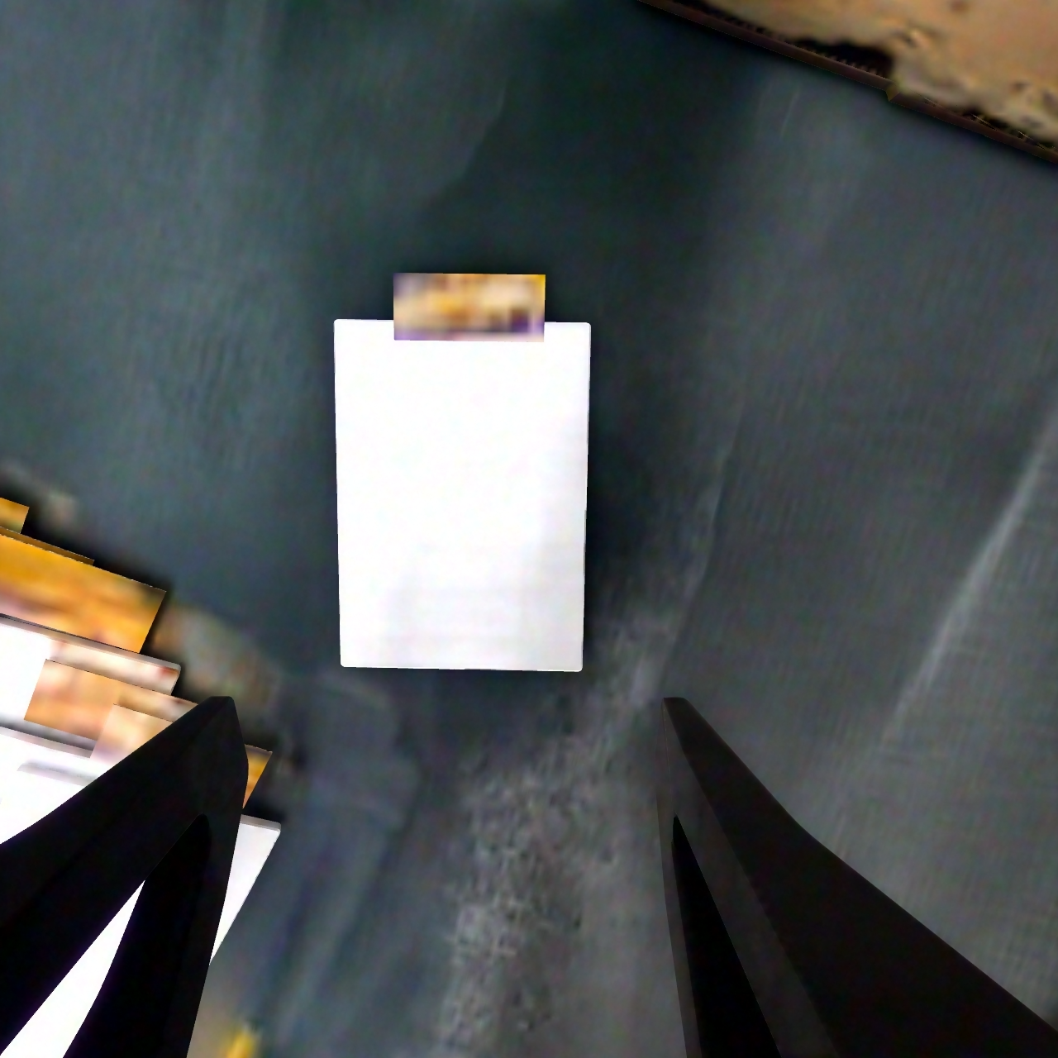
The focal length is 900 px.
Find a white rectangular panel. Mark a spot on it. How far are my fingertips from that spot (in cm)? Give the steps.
Where the fingertips would meet: at (449, 729), depth ≈ 12.0 cm
White rectangular panel: at (483, 567), depth ≈ 15.0 cm
Forward = object depth − fingertip depth = 15.0 − 12.0 = 3.0 cm
Right of the fingertips ≈ 0.3 cm
Down from the fingertips ≈ -2.0 cm
Distance = √(forward² + right² + down²) = √(3.0² + 0.3² + (-2.0)²) = 3.6 cm
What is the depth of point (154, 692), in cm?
15.1
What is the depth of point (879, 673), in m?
0.15
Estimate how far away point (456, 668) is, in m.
0.15
